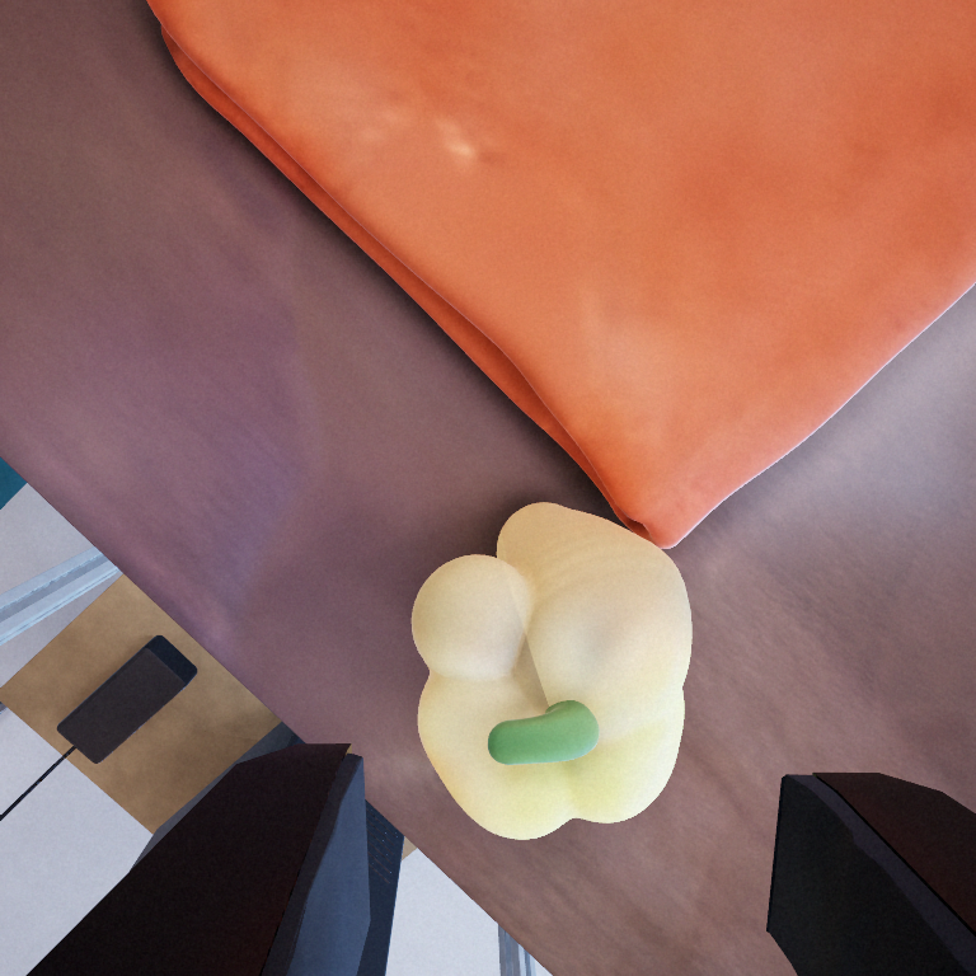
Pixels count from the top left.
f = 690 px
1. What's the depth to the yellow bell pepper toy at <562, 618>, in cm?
about 10.4 cm
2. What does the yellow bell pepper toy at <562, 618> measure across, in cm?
about 4.2 cm
